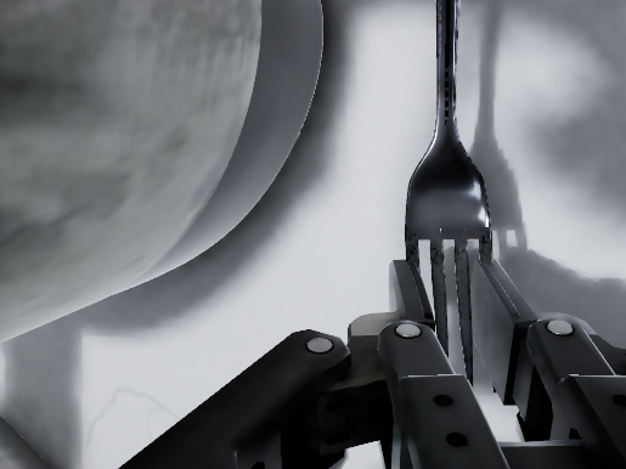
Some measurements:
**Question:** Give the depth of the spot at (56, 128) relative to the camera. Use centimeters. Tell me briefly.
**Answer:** It's about 12.3 cm away.

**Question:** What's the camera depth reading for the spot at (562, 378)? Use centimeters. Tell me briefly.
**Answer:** 10.6 cm from the camera.

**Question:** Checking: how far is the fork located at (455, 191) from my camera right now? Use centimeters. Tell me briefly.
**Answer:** Around 16.2 cm.

